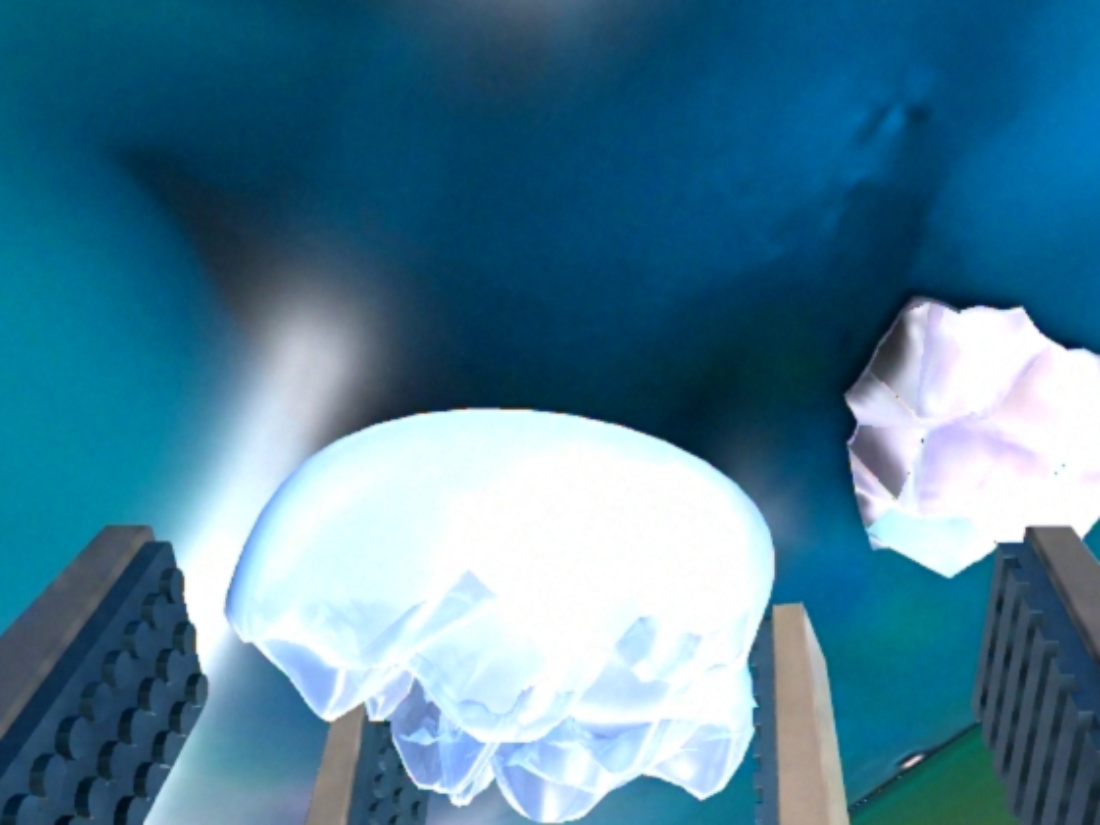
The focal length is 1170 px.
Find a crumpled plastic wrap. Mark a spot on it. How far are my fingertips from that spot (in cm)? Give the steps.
Where the fingertips would meet: pixel (596, 553), depth: about 12.1 cm
Crumpled plastic wrap: pixel (546, 545), depth: about 12.5 cm
Ahead = object depth - fingertip depth = 12.5 - 12.1 = 0.4 cm
Right of the fingertips: about -0.6 cm
Down from the fingertips: about -0.1 cm
Straight-line distance = sqrt(ahead^2 + right^2 + down^2) = sqrt(0.4^2 + (-0.6)^2 + (-0.1)^2) = 0.7 cm
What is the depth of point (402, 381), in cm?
22.1
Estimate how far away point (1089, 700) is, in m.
0.086
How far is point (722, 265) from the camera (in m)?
0.199
